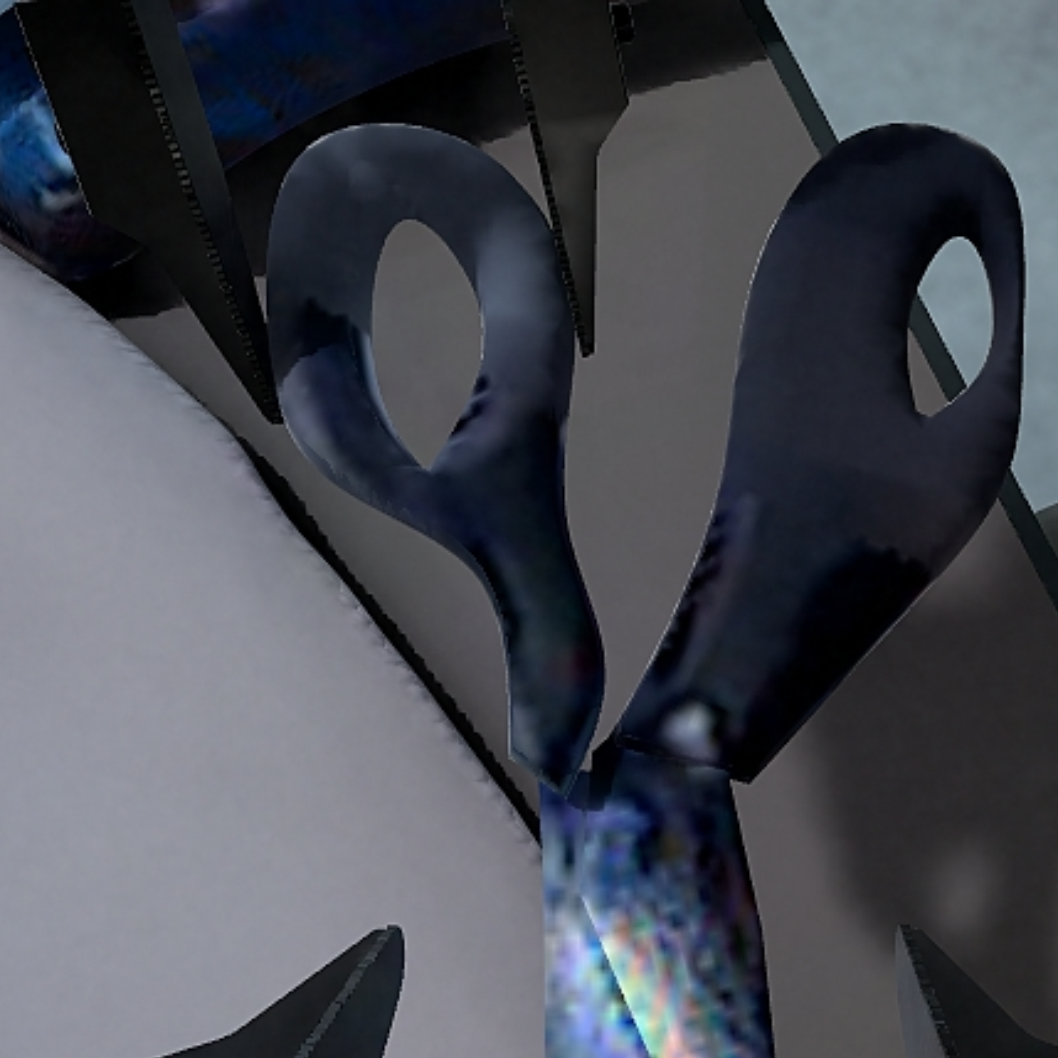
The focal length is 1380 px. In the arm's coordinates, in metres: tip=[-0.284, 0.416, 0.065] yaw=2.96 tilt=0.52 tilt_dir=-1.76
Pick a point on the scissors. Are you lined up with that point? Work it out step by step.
Scissors: at (654, 881)
Spot straight below the gripper: (661, 940)
Gap right in the image ≈ 0.000 m
Gap up in the image ≈ 0.008 m
Image right, in the arm's axes = (cos(yaw), sin(yaw)) = (cos(2.96), sin(2.96)) = (-0.984, 0.181)
Image up, in the arm's axes = (-sin(yaw), cos(yaw)) = (-0.181, -0.984)
Move = gap right × image right + gap up × image up = 0.000 × (-0.984, 0.181) + 0.008 × (-0.181, -0.984) = (-0.001, -0.008) m
Target = tip + move = (-0.284, 0.416) + (-0.001, -0.008) = (-0.285, 0.408) m
Distance to move = √((-0.001)² + (-0.008)²) = 0.008 m
Lined up (within 0.02 m)? 0.008 < 0.02, so yes
